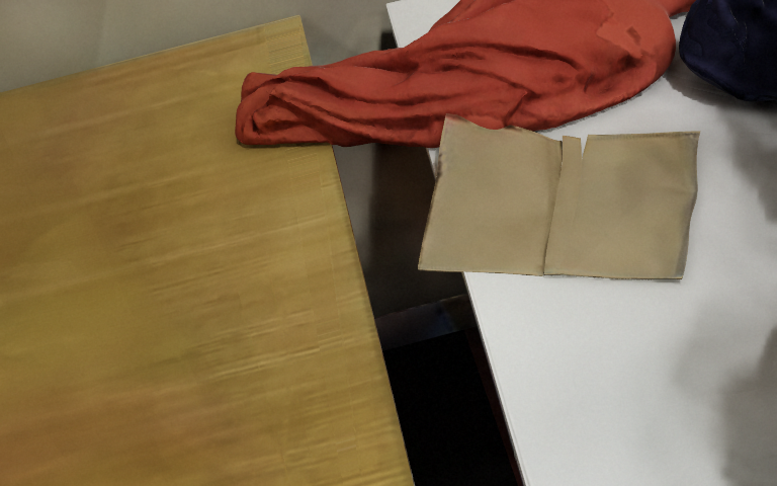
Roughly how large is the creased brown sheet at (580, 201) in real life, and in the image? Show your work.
Real span ≈ 22.3 cm
Edge pixels: (433, 192), (692, 209)
Span in the image = √((692 - 433)² + (209 - 192)²) = 260 px
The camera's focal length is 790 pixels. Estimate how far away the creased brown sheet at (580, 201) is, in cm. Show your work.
Depth = focal length × real span / span in the image = 790 × 22.3 / 260 = 67.8 cm
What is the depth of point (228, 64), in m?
0.956
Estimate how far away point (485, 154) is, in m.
0.738
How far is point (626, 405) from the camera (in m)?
0.560
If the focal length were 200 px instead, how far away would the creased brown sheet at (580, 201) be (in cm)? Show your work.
Depth = focal length × real span / span in the image = 200 × 22.3 / 260 = 17.2 cm
